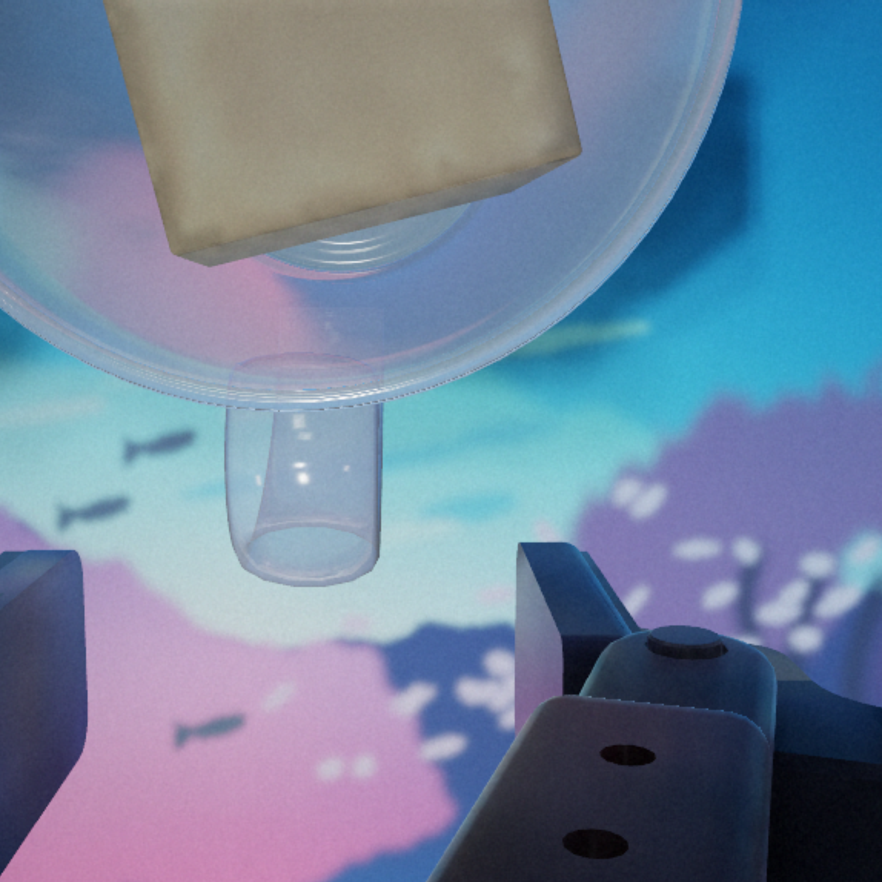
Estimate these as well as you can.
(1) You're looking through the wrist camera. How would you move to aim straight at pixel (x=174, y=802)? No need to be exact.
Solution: Left 4 centimetres, then down 8 centimetres
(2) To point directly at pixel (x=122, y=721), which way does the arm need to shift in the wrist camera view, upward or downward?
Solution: Down
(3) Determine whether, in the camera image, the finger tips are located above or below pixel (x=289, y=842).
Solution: Above
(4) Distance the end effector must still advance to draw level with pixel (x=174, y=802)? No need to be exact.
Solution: 13 centimetres
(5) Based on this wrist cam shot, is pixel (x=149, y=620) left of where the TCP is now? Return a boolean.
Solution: True
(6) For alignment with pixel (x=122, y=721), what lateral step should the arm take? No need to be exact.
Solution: Left 5 centimetres
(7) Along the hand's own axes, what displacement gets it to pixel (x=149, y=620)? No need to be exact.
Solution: Left 4 centimetres, then down 3 centimetres, then forward 13 centimetres
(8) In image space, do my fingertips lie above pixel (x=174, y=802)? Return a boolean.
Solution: True
